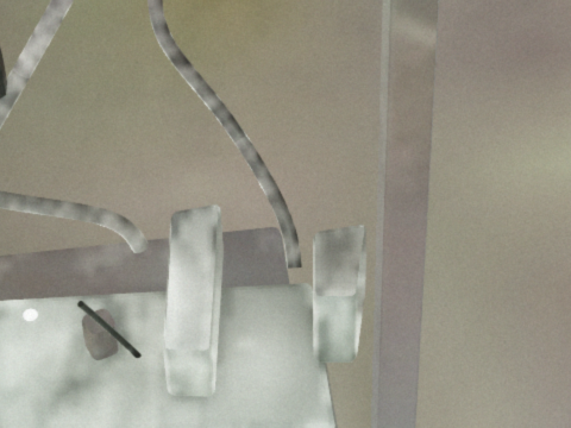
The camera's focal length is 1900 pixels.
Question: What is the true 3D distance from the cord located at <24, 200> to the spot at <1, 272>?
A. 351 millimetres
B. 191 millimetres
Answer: B.

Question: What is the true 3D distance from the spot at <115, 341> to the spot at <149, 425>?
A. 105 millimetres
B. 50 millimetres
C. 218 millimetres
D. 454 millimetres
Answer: B.

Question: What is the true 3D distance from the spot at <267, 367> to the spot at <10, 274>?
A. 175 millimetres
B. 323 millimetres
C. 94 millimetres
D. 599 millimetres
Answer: A.

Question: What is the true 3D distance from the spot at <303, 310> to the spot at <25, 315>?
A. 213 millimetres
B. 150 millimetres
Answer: B.

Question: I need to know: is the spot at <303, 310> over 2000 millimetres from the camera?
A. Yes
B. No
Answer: B.

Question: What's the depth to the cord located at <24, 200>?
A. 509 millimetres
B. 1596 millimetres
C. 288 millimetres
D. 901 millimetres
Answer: D.

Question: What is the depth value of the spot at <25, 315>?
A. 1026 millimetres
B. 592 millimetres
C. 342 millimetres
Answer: A.

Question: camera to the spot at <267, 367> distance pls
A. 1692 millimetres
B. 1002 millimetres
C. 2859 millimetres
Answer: B.

